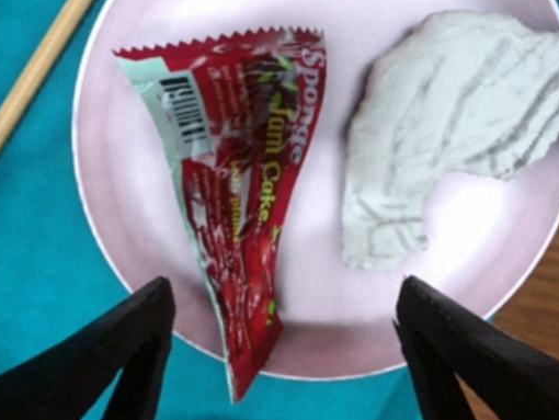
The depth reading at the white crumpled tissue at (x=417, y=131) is 11.7 centimetres.
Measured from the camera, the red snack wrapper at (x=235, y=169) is 12.5 centimetres away.
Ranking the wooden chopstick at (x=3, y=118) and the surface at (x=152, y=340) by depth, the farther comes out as the wooden chopstick at (x=3, y=118).
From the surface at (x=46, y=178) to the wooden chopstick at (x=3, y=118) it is 2.7 centimetres.
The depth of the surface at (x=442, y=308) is 7.7 centimetres.
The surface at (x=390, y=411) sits 18.1 centimetres from the camera.
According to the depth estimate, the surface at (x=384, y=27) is 13.1 centimetres from the camera.
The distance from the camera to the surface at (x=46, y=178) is 15.1 centimetres.
